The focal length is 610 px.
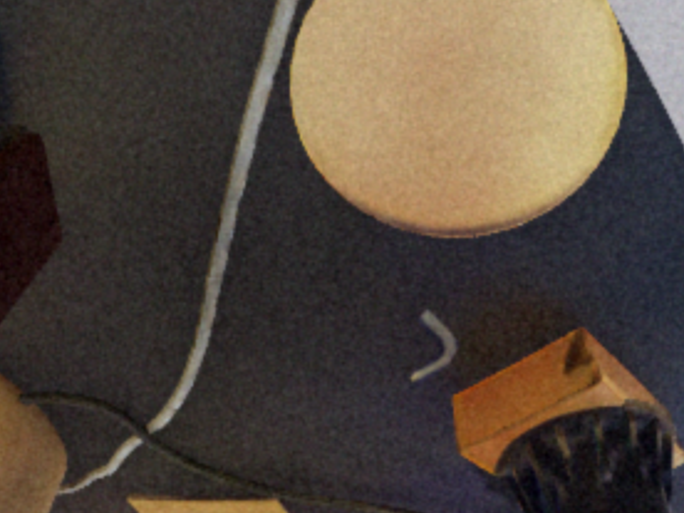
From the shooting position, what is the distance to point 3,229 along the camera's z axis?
65 mm

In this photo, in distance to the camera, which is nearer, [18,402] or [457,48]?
[457,48]

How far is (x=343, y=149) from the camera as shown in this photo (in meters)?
0.132

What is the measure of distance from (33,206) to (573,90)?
0.342 ft

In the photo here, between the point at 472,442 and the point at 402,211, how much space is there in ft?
0.224

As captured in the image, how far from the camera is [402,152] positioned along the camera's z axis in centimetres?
13.1

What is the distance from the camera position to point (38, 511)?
0.193 m

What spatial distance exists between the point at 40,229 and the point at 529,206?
0.104 meters

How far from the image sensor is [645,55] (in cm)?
11.3

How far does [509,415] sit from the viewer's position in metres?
0.157

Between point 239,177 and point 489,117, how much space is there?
5.7 centimetres

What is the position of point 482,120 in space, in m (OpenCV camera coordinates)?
(0.030, -0.029, 0.124)

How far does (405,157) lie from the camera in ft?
0.431

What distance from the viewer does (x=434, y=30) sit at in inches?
4.48

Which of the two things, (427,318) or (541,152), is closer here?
(541,152)

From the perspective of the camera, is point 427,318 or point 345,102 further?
point 427,318

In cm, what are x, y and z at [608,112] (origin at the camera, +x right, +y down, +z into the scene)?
(5.8, -3.0, 12.0)

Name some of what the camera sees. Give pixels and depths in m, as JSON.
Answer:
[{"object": "wooden cylinder", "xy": [464, 120], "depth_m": 0.125}]
